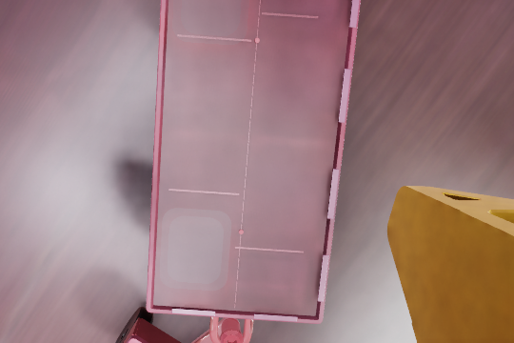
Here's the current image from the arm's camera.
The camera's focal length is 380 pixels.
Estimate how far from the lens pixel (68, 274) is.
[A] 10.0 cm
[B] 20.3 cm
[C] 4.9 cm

B

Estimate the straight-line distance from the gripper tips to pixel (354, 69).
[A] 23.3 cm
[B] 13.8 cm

B

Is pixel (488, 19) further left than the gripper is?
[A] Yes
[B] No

B

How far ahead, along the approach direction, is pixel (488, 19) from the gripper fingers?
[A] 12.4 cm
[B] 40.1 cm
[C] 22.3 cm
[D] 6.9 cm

A

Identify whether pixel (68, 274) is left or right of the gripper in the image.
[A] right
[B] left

B

